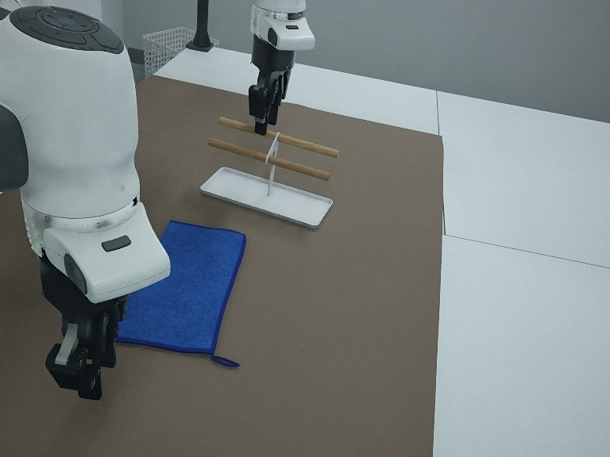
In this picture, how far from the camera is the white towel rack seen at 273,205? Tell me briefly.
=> It's 1160 mm away.
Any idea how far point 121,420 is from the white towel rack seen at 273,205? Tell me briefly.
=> Around 539 mm.
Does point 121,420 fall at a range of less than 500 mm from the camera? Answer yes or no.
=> no
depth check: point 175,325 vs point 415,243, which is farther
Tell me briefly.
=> Point 415,243, by depth.
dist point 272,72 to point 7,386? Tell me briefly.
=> Roughly 629 mm in a straight line.
